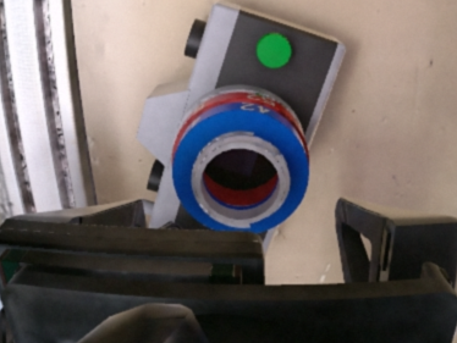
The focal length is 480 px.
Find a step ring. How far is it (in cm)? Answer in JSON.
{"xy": [204, 138], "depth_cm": 20.0}
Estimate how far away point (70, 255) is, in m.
0.102
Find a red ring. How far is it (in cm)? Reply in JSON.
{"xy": [221, 98], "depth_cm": 21.3}
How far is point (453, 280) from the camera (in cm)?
12.0
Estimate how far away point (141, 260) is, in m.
0.102
